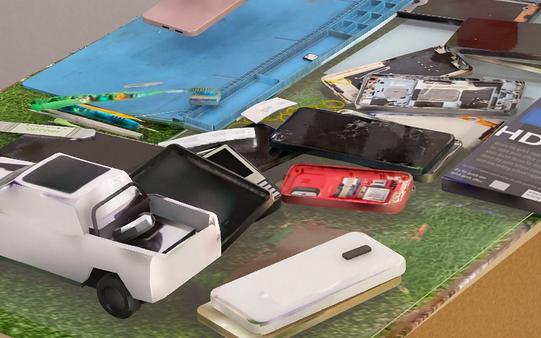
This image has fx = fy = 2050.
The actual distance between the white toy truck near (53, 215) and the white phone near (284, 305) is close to 0.21 meters.
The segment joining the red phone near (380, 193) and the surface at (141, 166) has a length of 0.23 meters.
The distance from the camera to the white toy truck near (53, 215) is 1.69 meters.
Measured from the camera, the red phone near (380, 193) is 1.82 meters away.
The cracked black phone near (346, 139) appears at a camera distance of 1.90 meters.
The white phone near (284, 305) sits 1.65 meters from the camera.
